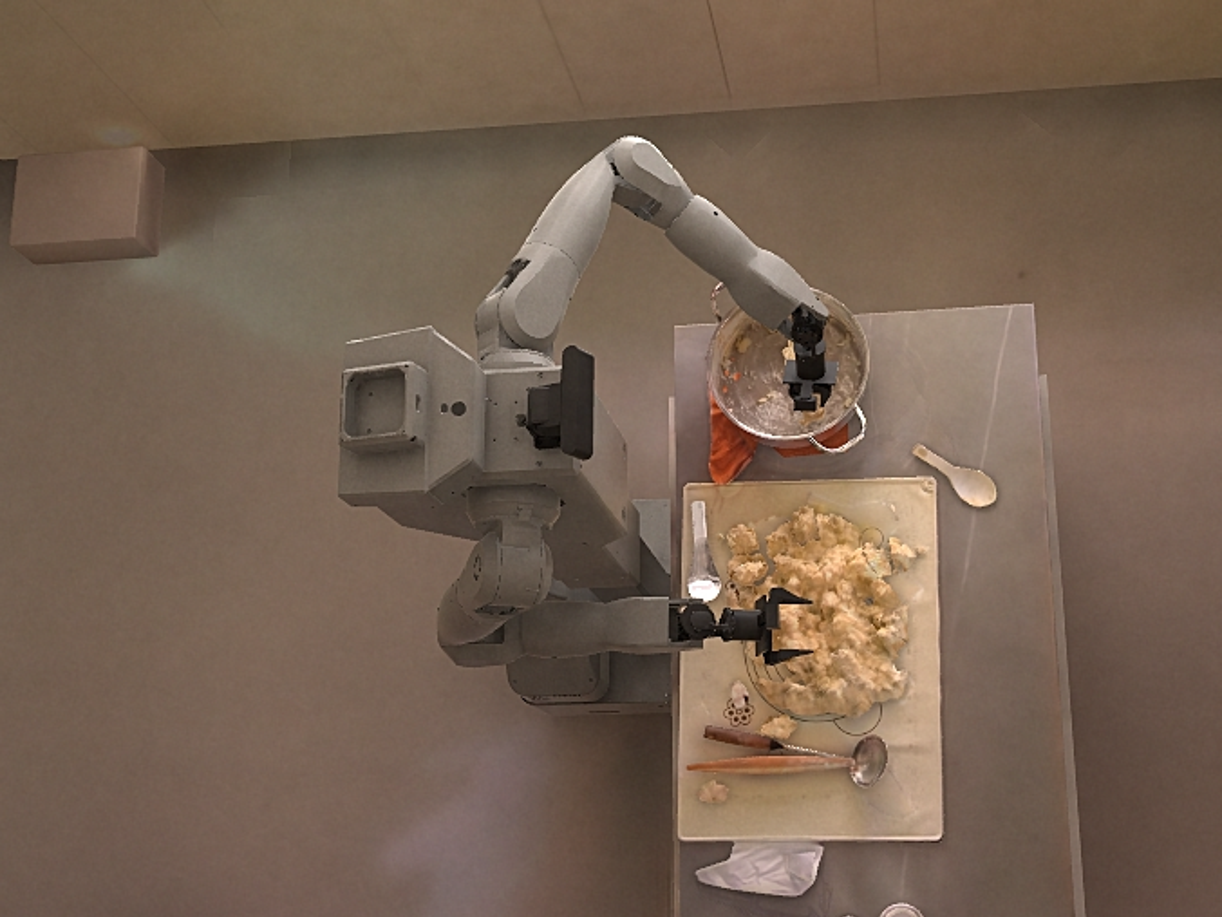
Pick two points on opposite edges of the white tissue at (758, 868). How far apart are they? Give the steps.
Real span ≈ 21.7 cm
Edge pixels: (701, 868), (816, 868)
Span in the image = 816 - 701 = 115 px
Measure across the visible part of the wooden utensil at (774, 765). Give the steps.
Real span ≈ 30.7 cm
Edge pixels: (692, 765), (855, 765)
Span in the image = 855 - 692 = 163 px
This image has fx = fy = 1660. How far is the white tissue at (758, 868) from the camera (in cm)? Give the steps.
Depth = focal length * real span / span in the image = 1660 * 21.7 / 115 = 313.2 cm
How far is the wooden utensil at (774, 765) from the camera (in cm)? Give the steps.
Depth = focal length * real span / span in the image = 1660 * 30.7 / 163 = 312.7 cm
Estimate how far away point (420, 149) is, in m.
4.664
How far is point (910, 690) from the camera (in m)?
3.148
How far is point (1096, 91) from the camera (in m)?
4.420
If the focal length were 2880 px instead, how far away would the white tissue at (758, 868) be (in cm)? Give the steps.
Depth = focal length * real span / span in the image = 2880 * 21.7 / 115 = 543.4 cm
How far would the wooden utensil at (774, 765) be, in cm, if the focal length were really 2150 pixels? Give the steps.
Depth = focal length * real span / span in the image = 2150 * 30.7 / 163 = 404.9 cm
